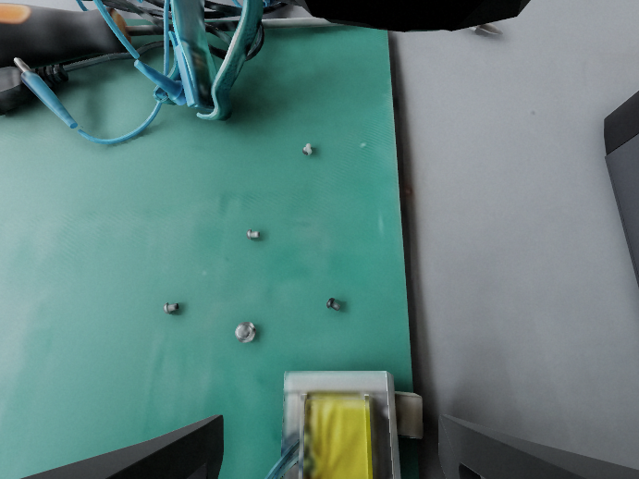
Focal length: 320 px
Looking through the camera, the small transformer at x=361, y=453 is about 91 millimeters away.
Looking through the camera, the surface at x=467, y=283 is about 147 millimeters away.
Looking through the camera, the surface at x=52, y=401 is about 129 millimeters away.
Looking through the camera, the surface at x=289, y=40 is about 194 millimeters away.
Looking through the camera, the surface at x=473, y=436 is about 81 millimeters away.
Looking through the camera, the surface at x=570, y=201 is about 161 millimeters away.
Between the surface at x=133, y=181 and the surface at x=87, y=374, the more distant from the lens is the surface at x=133, y=181.
